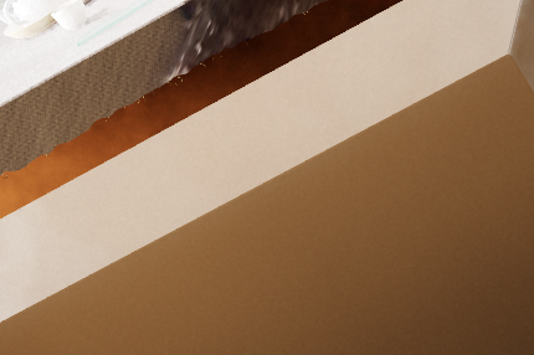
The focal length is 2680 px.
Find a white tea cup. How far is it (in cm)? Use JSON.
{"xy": [63, 14], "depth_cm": 464.8}
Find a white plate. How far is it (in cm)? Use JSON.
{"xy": [16, 29], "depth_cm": 493.9}
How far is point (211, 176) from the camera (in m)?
2.761
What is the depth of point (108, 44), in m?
4.356
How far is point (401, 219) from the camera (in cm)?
260.8
